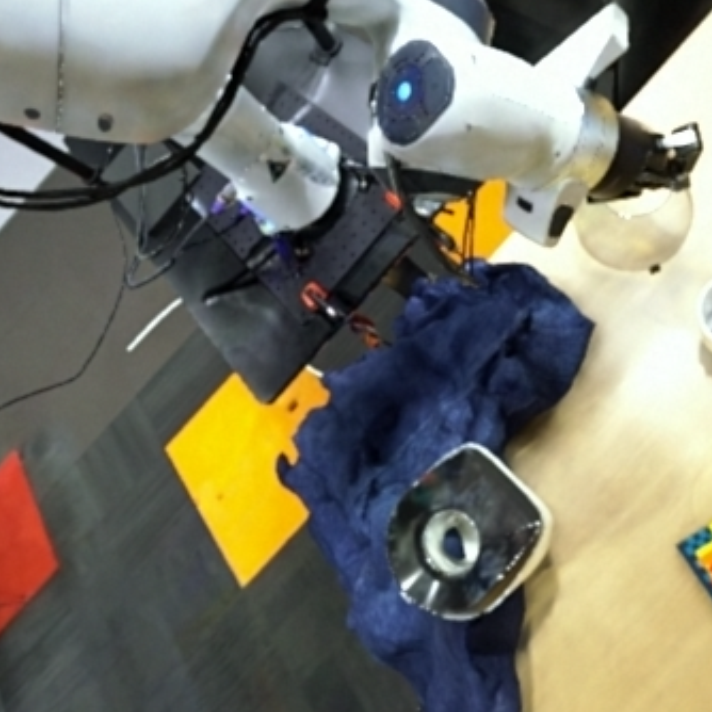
How far does the clear lid at pixel 612,231 lie from the point of view of this shot? Use centimetres.
50.9
Checking: how far is the popcorn maker at pixel 425,570 from my camera right now? Use centimetres.
53.9
what depth is the surface at 374,131 at
Use centimetres.
42.0
Range to the surface at 548,13? Use centimetres.
170.7
